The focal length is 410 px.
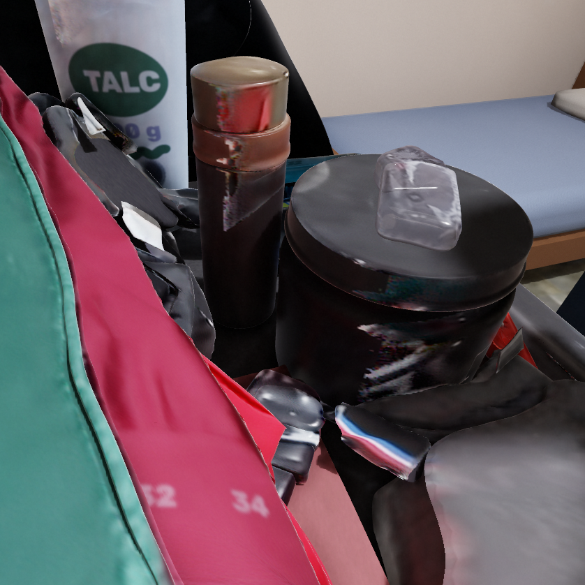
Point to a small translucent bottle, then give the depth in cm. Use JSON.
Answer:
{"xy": [428, 217], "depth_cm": 17.4}

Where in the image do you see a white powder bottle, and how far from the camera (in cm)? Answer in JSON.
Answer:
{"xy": [116, 21], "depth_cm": 23.9}

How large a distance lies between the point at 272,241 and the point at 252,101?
9.0 cm

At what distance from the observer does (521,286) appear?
14.62 inches

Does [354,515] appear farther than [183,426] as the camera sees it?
Yes

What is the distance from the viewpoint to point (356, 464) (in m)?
0.238

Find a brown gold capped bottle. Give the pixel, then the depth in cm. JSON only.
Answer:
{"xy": [246, 165], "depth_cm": 21.1}

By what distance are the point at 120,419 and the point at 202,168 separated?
14.6 cm

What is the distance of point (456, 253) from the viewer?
18.3 cm

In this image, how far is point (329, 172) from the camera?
0.231 meters

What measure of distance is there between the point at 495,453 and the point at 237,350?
15.9 centimetres

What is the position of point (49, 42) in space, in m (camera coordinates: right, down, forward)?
(-0.168, -0.173, 0.256)

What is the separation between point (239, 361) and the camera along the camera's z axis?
27.9 centimetres

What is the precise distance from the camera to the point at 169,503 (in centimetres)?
11.2

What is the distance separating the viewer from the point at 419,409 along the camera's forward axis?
8.47 inches

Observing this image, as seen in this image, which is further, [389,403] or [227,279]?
[227,279]

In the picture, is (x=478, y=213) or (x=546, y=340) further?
(x=546, y=340)

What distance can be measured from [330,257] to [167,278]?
103mm

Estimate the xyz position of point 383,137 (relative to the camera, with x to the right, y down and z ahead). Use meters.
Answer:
(0.429, -0.759, 2.020)

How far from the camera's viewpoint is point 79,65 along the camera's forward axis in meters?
0.258
